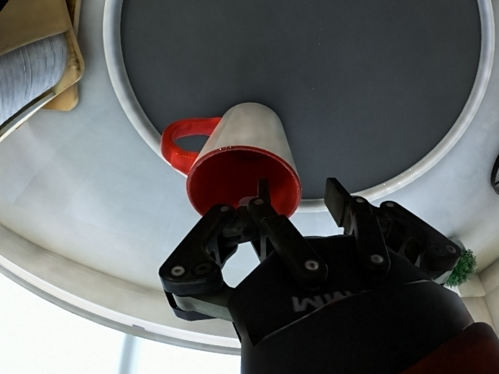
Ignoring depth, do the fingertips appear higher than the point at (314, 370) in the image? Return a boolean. true
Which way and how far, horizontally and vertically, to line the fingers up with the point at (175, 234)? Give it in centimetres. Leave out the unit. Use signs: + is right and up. (-19.3, -17.8)
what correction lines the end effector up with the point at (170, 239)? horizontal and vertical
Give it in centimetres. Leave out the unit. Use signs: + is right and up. (-20.8, -19.2)
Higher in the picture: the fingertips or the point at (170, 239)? the fingertips
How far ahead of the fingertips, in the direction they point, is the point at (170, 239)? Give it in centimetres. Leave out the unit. 20.4
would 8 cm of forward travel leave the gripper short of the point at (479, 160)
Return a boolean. true
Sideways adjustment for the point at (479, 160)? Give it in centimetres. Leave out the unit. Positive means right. 37.9
